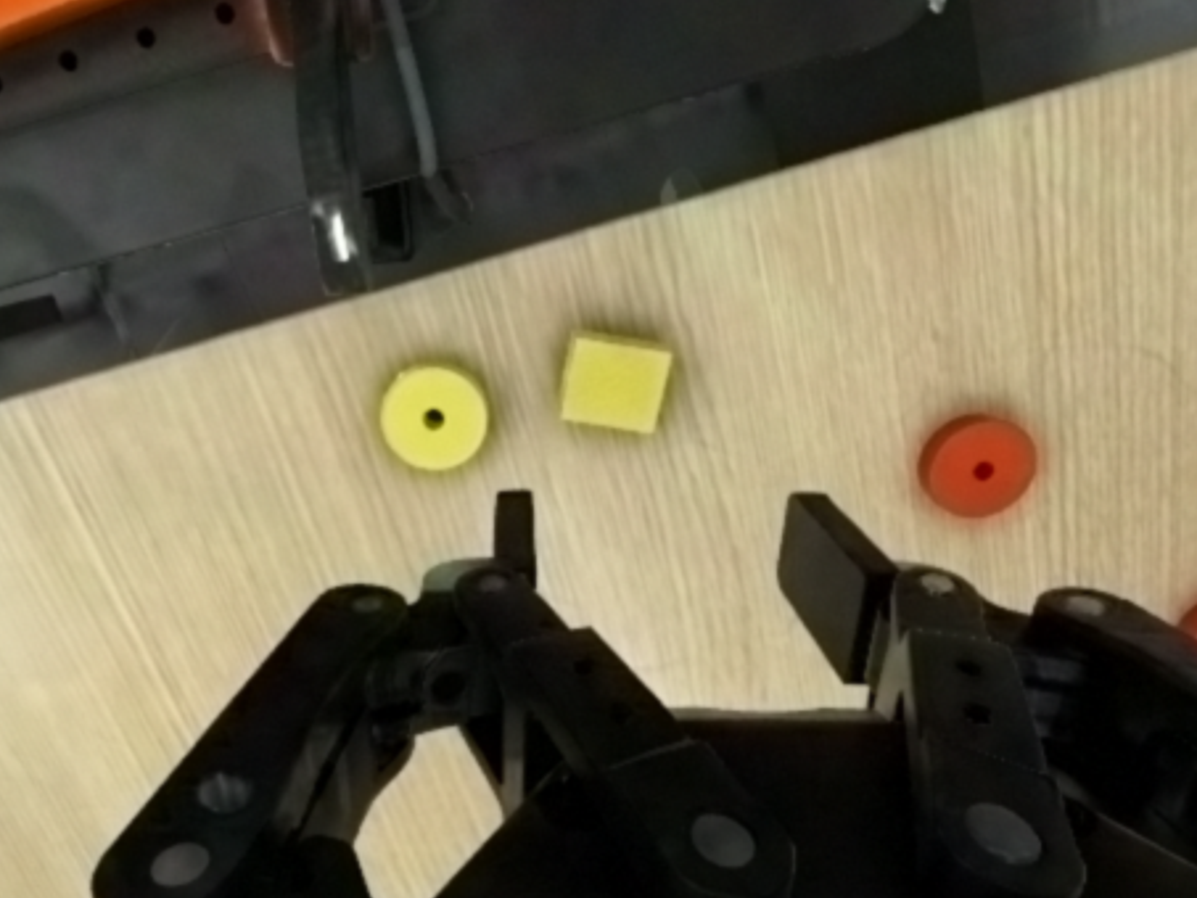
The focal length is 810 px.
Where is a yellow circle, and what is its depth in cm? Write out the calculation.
Location: (413, 397)
Opposite edges: (381, 415), (488, 415)
Size in the image = 488 - 381 = 107 px
True size ≈ 3.6 cm
Depth = focal length * true size / size in the image = 810 * 3.6 / 107 = 27.3 cm
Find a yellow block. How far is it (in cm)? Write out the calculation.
Location: (614, 394)
Opposite edges: (563, 373), (663, 389)
Size in the image = sqrt((663 - 563)^2 + (389 - 373)^2) = 101 px
True size ≈ 3.3 cm
Depth = focal length * true size / size in the image = 810 * 3.3 / 101 = 26.5 cm
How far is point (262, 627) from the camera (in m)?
0.32
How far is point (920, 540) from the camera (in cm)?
30.0
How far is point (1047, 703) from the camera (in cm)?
11.7
